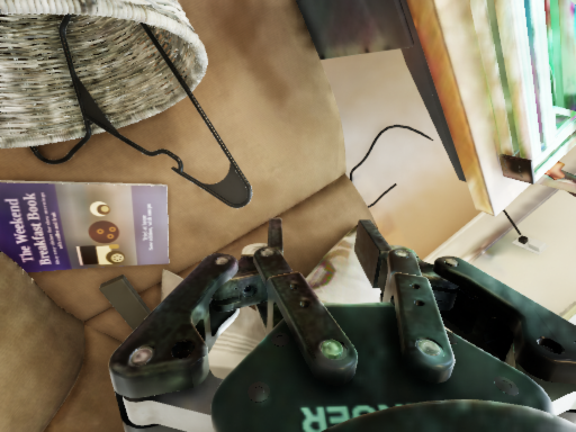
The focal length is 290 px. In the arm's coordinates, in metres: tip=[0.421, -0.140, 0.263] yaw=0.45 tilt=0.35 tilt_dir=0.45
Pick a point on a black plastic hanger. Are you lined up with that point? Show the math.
Black plastic hanger: at (236, 182)
Going straight down, the gripper lands at: (228, 154)
Offset right in the image ≈ 0.008 m
Offset up in the image ≈ -0.037 m
Image right, in the arm's axes = (cos(yaw), sin(yaw)) = (cos(0.45), sin(0.45)) = (0.900, 0.435)
Image up, in the arm's axes = (-sin(yaw), cos(yaw)) = (-0.435, 0.900)
Move = offset right × image right + offset up × image up = 0.008 × (0.900, 0.435) + (-0.037) × (-0.435, 0.900) = (0.023, -0.030) m
Target = tip + move = (0.421, -0.140) + (0.023, -0.030) = (0.444, -0.170) m
Distance to move = √(0.023² + (-0.030)²) = 0.038 m
Lined up (within 0.02 m)? 0.038 ≥ 0.02, so no
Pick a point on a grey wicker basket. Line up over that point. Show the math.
Grey wicker basket: at (150, 81)
Going straight down, the gripper lands at: (228, 154)
Offset right in the image ≈ -0.081 m
Offset up in the image ≈ 0.083 m
Image right, in the arm's axes = (cos(yaw), sin(yaw)) = (cos(0.45), sin(0.45)) = (0.900, 0.435)
Image up, in the arm's axes = (-sin(yaw), cos(yaw)) = (-0.435, 0.900)
Move = offset right × image right + offset up × image up = -0.081 × (0.900, 0.435) + 0.083 × (-0.435, 0.900) = (-0.109, 0.039) m
Target = tip + move = (0.421, -0.140) + (-0.109, 0.039) = (0.312, -0.101) m
Distance to move = √((-0.109)² + 0.039²) = 0.116 m
Already lined up (within 0.02 m)? 0.116 ≥ 0.02, so no
